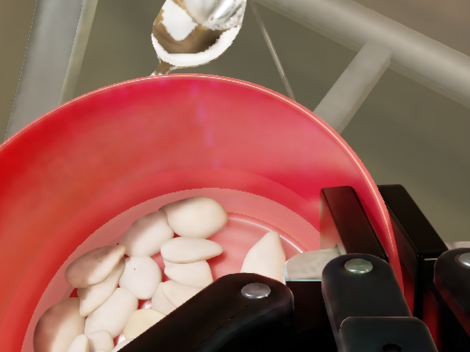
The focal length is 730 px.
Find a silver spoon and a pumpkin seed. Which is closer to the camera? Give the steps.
Silver spoon: pixel (202, 9), depth: about 38.7 cm
Pumpkin seed: pixel (98, 337), depth: about 20.1 cm
Comparison: 20.1 < 38.7
Answer: pumpkin seed
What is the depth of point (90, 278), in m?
0.21
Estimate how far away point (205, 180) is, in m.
0.21
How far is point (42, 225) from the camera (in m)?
0.21
